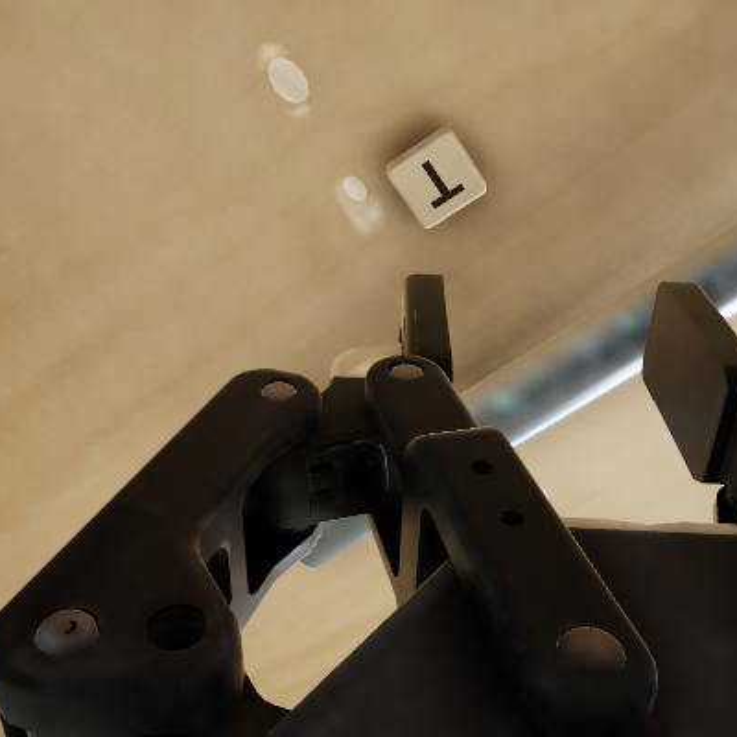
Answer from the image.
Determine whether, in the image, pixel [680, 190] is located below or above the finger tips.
Pixel [680, 190] appears above the finger tips in the image.
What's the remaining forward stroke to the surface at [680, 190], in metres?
The surface at [680, 190] is 0.053 metres ahead.
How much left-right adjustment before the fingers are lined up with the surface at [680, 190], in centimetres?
Roughly 4.1 centimetres to the right.
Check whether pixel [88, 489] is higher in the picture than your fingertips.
No.
